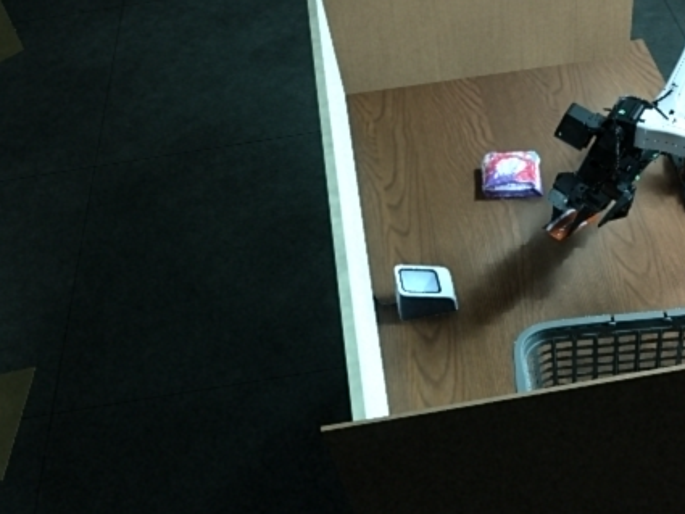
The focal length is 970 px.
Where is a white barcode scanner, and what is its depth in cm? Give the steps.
Location: (431, 284)
Edge pixels: (420, 266), (429, 315)
Span in pixels = sqrt((429 - 420)^2 + (315 - 266)^2) = 50 px
True span ≈ 10.8 cm
Distance = focal length * true span / span in pixels = 970 * 10.8 / 50 = 209.5 cm
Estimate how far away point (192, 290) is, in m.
3.251
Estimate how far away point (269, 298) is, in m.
3.192
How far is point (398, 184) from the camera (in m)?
2.373
